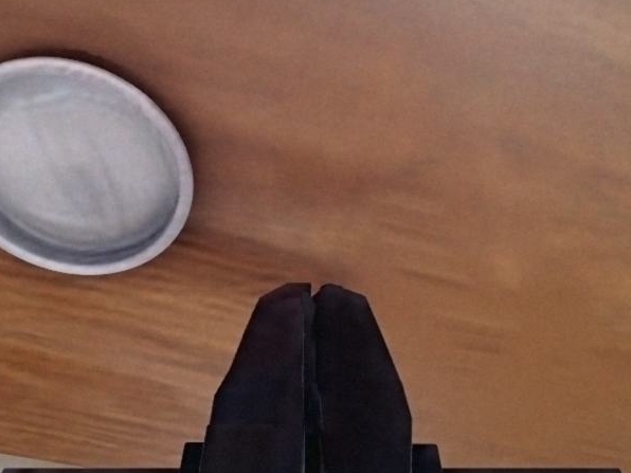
The nearer to the camera, of the point at (450, 319) and the point at (354, 68), is the point at (354, 68).
The estimated depth of the point at (425, 19) from the camera is 14.7 centimeters.
The real-world distance between the point at (554, 21) and the point at (354, 68) is approximately 4.9 centimeters.
Seen from the camera, the point at (19, 284) lies at a depth of 19.2 centimeters.
The camera depth at the point at (20, 114) is 15.9 centimeters.
